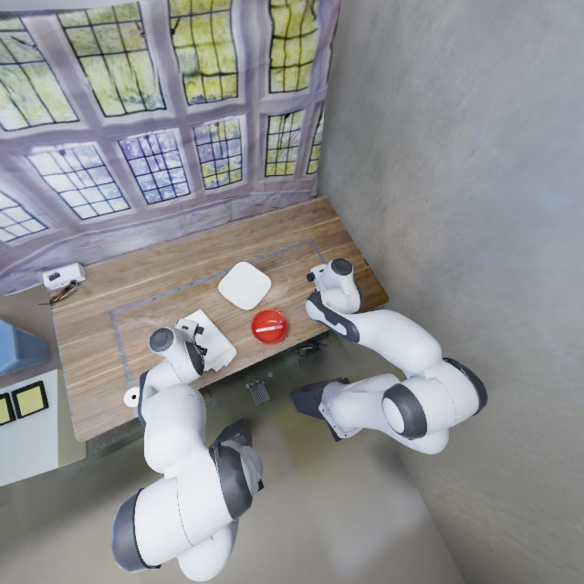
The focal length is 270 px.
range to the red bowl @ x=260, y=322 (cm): 125
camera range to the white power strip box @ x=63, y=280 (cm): 116
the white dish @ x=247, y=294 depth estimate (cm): 130
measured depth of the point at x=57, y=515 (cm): 156
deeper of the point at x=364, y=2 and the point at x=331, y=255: point at x=331, y=255
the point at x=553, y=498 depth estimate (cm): 95
